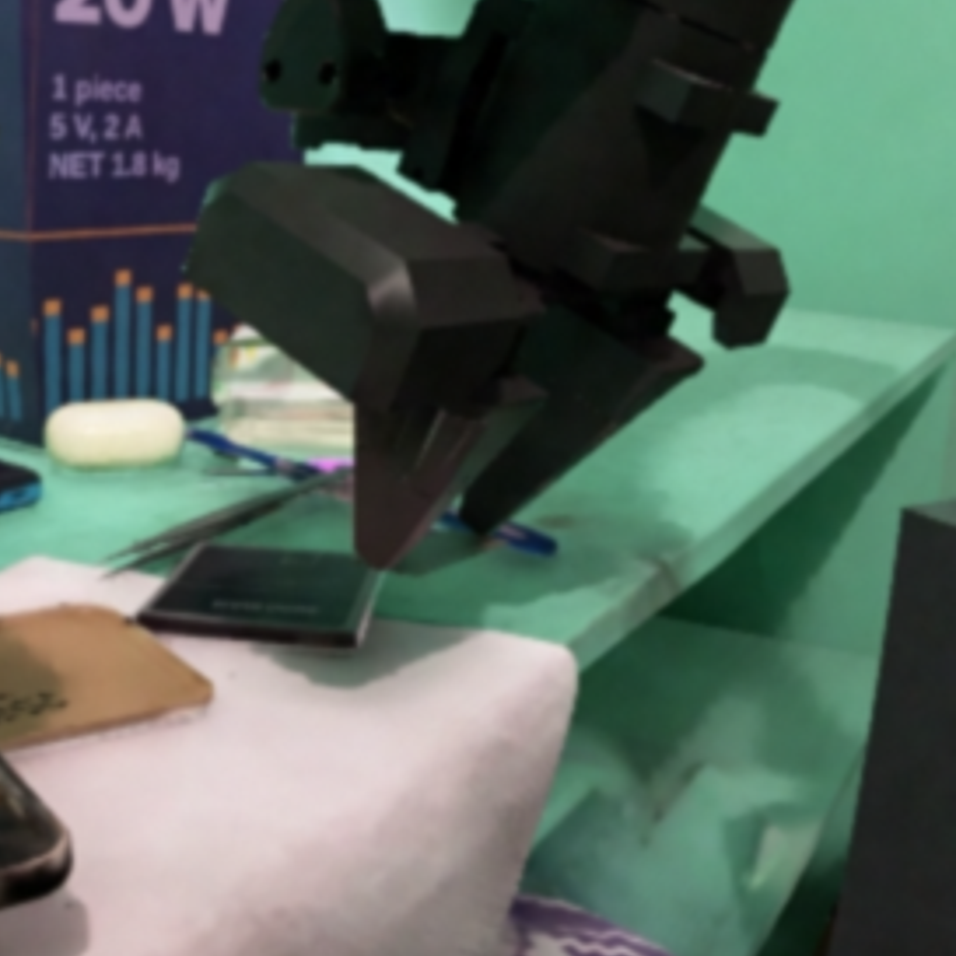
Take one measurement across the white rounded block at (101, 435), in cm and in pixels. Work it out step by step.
Physical size ≈ 5.9 cm
Edge pixels: (45, 435), (184, 435)
Size in the image = 184 − 45 = 139 px
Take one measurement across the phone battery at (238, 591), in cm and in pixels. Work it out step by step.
Physical size ≈ 6.4 cm
Edge pixels: (161, 586), (374, 602)
Size in the image = √((374 − 161)² + (602 − 586)²) = 214 px
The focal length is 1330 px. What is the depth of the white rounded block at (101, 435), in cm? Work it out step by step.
Distance from the camera = focal length × physical size / size in the image = 1330 × 5.9 / 139 = 56.5 cm
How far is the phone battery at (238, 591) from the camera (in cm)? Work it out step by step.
Distance from the camera = focal length × physical size / size in the image = 1330 × 6.4 / 214 = 39.8 cm
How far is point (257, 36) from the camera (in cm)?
61.9
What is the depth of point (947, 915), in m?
0.555
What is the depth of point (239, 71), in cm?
61.5
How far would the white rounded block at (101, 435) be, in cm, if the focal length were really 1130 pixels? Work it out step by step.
Distance from the camera = focal length × physical size / size in the image = 1130 × 5.9 / 139 = 48.0 cm
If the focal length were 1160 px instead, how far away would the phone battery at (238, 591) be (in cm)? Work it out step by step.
Distance from the camera = focal length × physical size / size in the image = 1160 × 6.4 / 214 = 34.7 cm
